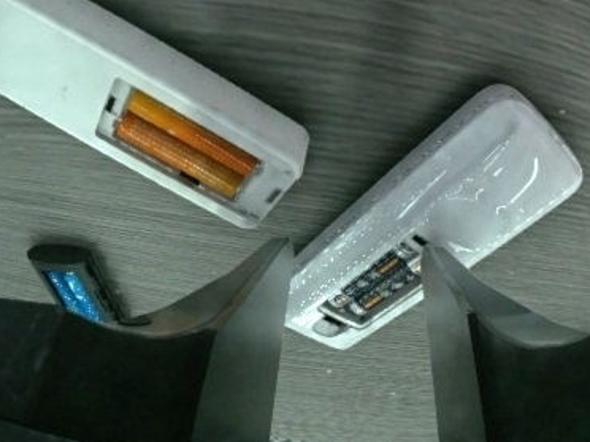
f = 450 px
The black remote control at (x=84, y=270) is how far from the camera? 195 mm
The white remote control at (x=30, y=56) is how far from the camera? 115 mm
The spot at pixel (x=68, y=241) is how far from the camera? 202 mm
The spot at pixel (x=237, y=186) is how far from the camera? 141 mm
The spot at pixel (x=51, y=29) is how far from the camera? 108 mm
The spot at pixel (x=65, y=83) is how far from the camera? 120 mm
